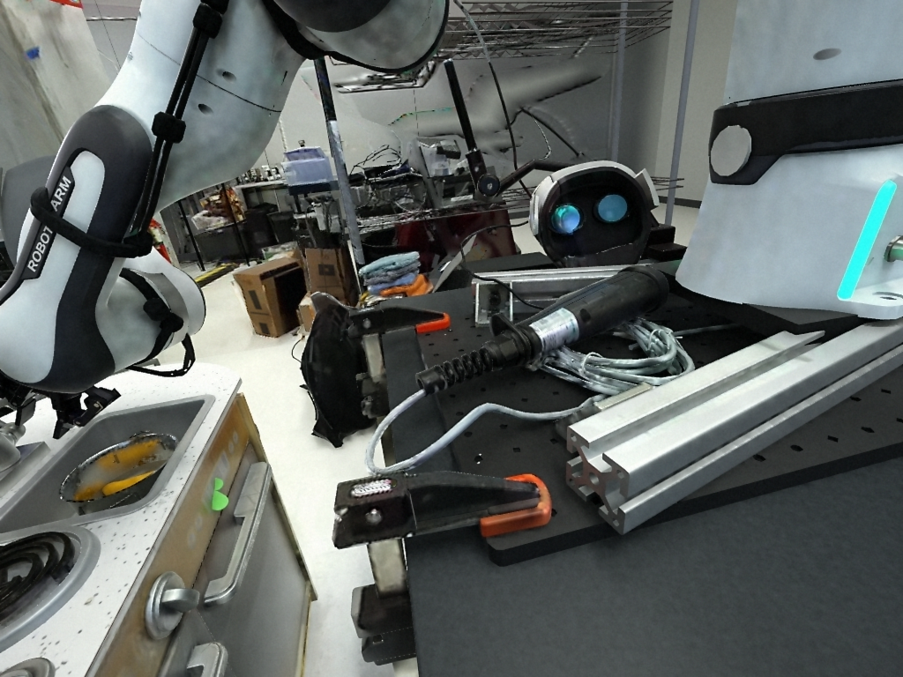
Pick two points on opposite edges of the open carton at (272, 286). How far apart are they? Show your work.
True span ≈ 44.8 cm
Edge pixels: (264, 262), (288, 330)
Span in the image = √((288 - 264)² + (330 - 262)²) = 72 px
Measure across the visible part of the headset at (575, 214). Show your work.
True span ≈ 15.8 cm
Edge pixels: (529, 217), (650, 210)
Span in the image = √((650 - 529)² + (217 - 210)²) = 121 px
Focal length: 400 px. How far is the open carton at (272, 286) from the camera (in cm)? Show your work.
Distance = focal length × true span / span in the image = 400 × 44.8 / 72 = 248.9 cm
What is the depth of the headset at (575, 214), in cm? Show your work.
Distance = focal length × true span / span in the image = 400 × 15.8 / 121 = 52.2 cm
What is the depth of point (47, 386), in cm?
34.1
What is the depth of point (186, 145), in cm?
31.0
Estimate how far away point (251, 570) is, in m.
0.626
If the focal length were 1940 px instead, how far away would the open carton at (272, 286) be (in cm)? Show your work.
Distance = focal length × true span / span in the image = 1940 × 44.8 / 72 = 1207.1 cm
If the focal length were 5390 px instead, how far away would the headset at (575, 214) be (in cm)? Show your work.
Distance = focal length × true span / span in the image = 5390 × 15.8 / 121 = 703.8 cm
